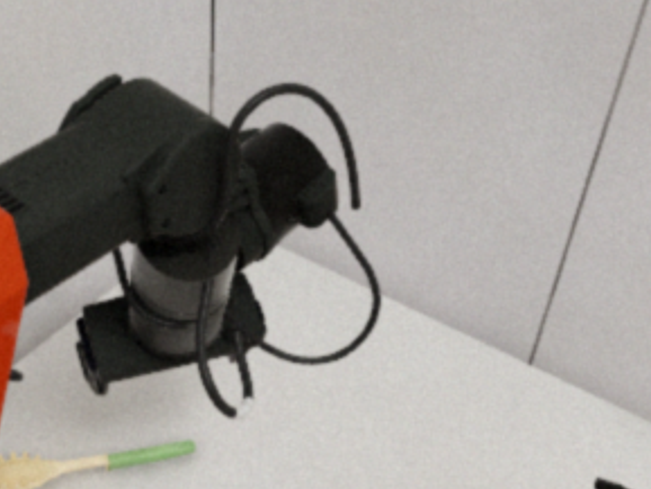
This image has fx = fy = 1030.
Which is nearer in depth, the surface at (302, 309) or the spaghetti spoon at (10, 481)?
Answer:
The spaghetti spoon at (10, 481)
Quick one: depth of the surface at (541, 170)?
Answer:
~91.7cm
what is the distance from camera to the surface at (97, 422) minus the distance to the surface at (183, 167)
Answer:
~42.4cm
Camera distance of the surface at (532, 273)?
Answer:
~97.5cm
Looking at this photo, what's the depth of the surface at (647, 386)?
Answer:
~95.8cm
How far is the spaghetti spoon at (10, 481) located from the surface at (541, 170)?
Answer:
~53.1cm
